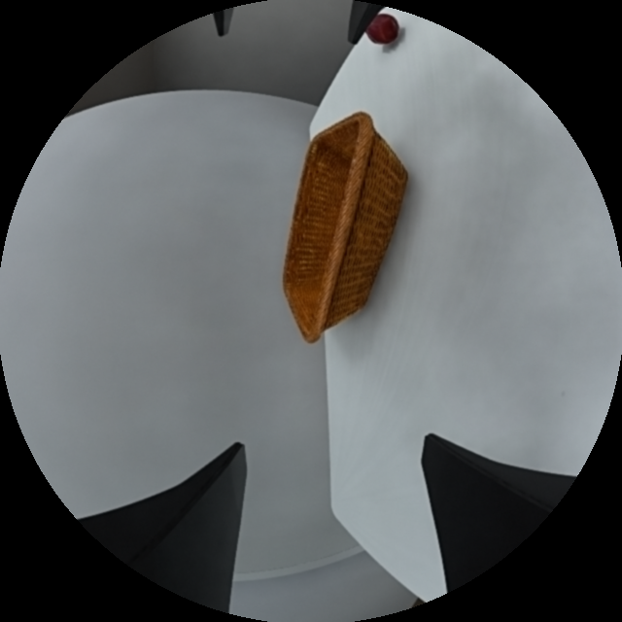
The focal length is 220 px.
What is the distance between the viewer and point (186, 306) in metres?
0.394

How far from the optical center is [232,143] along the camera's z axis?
50.3 cm

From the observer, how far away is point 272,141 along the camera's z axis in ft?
1.822

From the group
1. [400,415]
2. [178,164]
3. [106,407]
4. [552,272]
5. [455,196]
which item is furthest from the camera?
[178,164]

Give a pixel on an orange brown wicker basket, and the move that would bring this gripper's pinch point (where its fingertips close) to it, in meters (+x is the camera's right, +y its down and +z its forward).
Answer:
[367,174], offset (0.048, -0.182, 0.124)

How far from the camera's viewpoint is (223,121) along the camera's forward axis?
1.660 ft

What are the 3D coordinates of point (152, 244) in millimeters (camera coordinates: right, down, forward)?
(-361, -151, 382)

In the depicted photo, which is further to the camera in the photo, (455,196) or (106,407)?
(106,407)

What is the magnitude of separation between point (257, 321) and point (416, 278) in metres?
0.325

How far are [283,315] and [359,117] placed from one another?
39.0cm

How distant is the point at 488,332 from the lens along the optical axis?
140 mm

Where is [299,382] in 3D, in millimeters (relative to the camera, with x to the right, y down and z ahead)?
(-24, 155, 450)

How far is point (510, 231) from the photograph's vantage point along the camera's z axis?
0.374 feet

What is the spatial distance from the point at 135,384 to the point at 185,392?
11.5 cm

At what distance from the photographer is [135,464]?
27.5 centimetres

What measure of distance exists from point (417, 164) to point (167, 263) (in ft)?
1.603

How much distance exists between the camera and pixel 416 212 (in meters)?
0.217

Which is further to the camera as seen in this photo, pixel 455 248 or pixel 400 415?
pixel 400 415
